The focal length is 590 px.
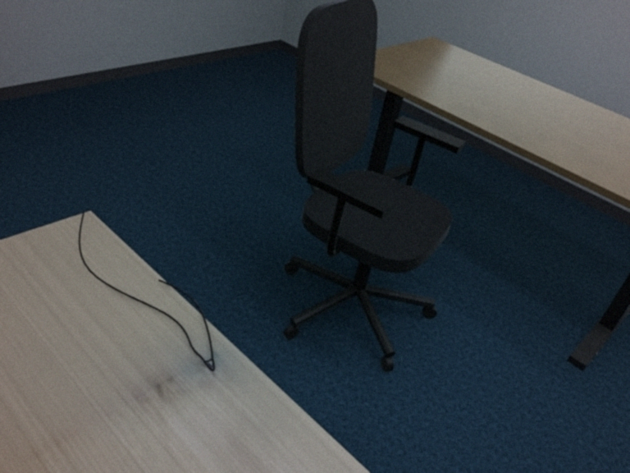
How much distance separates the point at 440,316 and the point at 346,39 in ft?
3.82

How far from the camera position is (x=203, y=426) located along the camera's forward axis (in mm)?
1021

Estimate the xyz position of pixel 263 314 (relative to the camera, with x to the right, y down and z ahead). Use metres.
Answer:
(-0.195, 0.298, 2.259)

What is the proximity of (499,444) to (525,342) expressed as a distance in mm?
551

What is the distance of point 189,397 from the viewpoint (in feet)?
3.49

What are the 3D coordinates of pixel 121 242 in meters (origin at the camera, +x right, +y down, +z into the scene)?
(-0.447, 0.014, 1.376)

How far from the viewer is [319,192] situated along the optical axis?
211.4 centimetres

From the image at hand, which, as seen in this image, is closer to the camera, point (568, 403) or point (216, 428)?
point (216, 428)

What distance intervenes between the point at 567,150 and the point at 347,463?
5.188 feet

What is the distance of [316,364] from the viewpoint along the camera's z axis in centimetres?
210.4

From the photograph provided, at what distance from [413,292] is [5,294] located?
1686mm

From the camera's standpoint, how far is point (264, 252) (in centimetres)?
256.5

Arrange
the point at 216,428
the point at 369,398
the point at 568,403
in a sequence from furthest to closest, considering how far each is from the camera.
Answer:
the point at 568,403 → the point at 369,398 → the point at 216,428

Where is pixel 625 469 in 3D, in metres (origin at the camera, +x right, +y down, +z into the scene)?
(1.024, 0.767, 1.958)

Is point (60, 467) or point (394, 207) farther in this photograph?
point (394, 207)

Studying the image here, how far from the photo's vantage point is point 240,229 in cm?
267.0

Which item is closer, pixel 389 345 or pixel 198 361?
pixel 198 361

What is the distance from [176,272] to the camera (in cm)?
237.2

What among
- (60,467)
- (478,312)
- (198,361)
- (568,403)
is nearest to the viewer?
(60,467)

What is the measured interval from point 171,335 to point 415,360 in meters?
1.25

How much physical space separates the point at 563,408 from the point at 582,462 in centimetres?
21.8

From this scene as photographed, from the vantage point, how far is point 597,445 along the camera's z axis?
2.02 m

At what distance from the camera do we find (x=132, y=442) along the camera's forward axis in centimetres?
97.5
